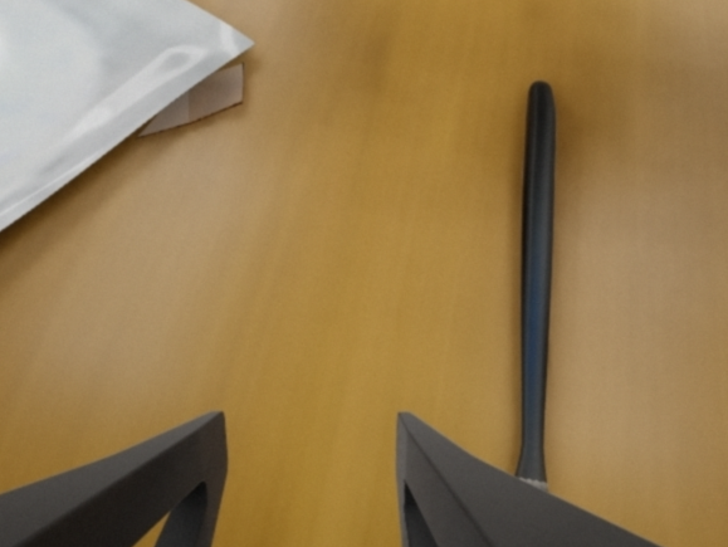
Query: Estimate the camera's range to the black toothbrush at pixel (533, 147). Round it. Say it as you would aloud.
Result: Seven inches
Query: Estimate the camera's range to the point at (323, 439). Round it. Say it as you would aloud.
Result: Six inches
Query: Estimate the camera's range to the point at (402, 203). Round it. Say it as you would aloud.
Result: Seven inches
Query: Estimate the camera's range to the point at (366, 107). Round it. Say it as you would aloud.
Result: Eight inches
